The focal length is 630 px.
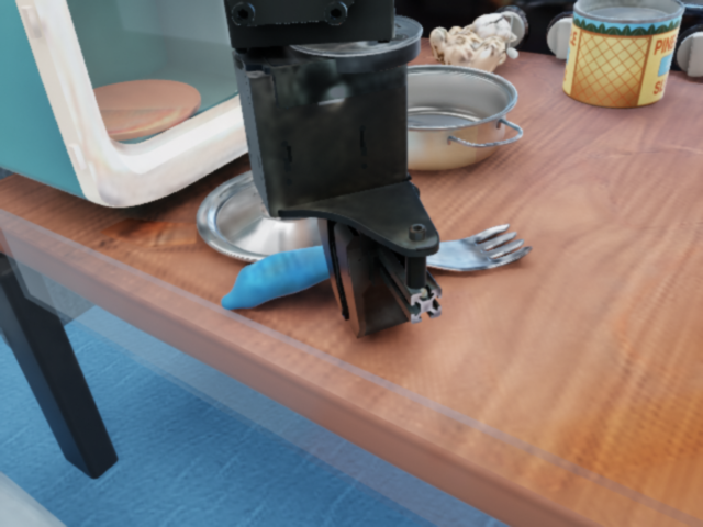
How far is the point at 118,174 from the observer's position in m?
0.288

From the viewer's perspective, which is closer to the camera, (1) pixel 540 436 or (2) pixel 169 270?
(1) pixel 540 436

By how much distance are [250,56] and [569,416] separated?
15.2 centimetres

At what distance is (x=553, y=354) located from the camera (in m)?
0.235

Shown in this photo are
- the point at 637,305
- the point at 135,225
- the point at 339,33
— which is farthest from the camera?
the point at 135,225

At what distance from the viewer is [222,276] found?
0.935 feet

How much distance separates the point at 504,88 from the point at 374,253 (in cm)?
21.6

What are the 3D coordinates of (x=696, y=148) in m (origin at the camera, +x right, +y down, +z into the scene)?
(0.197, -0.066, 0.363)

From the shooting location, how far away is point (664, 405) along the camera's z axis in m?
0.213

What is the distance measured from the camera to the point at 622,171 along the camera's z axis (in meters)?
0.345

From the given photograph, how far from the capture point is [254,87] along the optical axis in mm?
172

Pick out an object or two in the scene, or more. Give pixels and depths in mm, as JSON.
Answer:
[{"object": "leopard plush toy", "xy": [486, 31], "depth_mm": 469}, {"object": "fork", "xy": [312, 264], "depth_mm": 258}, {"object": "silver pan", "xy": [442, 102], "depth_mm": 417}]

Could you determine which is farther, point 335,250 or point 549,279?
point 549,279

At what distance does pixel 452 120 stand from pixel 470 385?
0.754ft

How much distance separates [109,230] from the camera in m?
0.322

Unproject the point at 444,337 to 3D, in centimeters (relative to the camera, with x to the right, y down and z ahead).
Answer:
(3.6, 2.9, 24.5)

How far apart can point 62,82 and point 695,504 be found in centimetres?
26.6

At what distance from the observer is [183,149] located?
31.9cm
